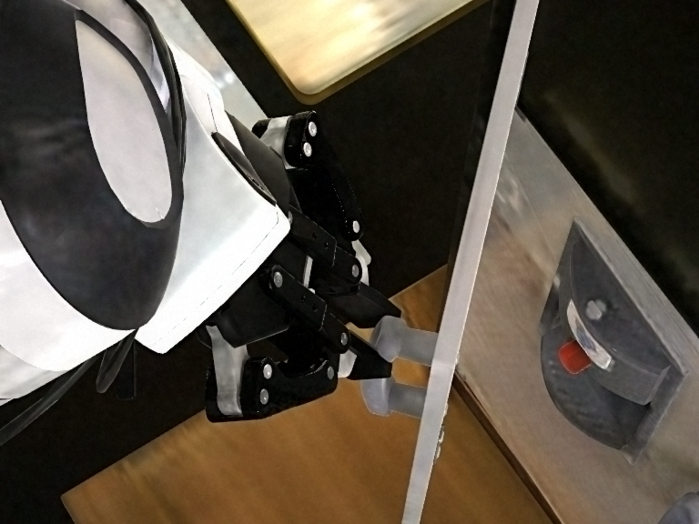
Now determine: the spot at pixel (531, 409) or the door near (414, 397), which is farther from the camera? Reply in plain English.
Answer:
The spot at pixel (531, 409) is further away.
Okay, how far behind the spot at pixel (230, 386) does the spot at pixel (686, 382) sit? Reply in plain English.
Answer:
The spot at pixel (686, 382) is 37.7 cm farther back.
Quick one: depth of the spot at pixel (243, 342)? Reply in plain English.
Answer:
The camera is 76.6 cm from the spot at pixel (243, 342).
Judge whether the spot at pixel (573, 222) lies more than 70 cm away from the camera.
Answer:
yes
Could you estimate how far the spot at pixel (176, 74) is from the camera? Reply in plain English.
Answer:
66.8 cm.
